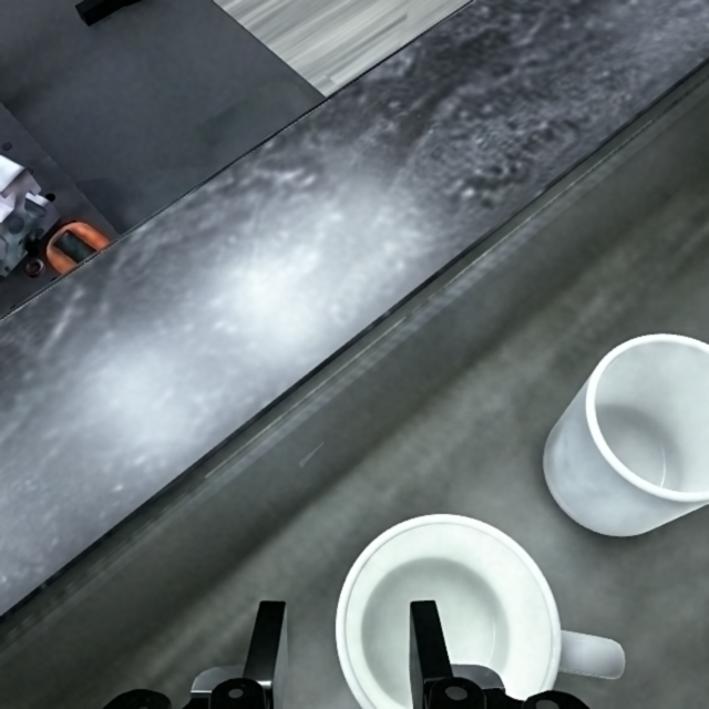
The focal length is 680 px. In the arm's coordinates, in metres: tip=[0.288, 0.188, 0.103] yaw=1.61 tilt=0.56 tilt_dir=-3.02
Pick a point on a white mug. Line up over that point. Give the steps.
White mug: at (636, 414)
Spot straight below the gripper: (362, 641)
Error right in the image ≈ 0.138 m
Error up in the image ≈ 0.106 m
Image right, in the arm's axes = (cos(yaw), sin(yaw)) = (cos(1.61), sin(1.61)) = (-0.039, 0.999)
Image up, in the arm's axes = (-sin(yaw), cos(yaw)) = (-0.999, -0.039)
Move = error right × image right + error up × image up = 0.138 × (-0.039, 0.999) + 0.106 × (-0.999, -0.039) = (-0.111, 0.134) m
New position = tip + move = (0.288, 0.188) + (-0.111, 0.134) = (0.177, 0.322) m
Length of the move = √((-0.111)² + 0.134²) = 0.174 m
Lined up to begin with (within 0.02 m)? 0.174 ≥ 0.02, so no
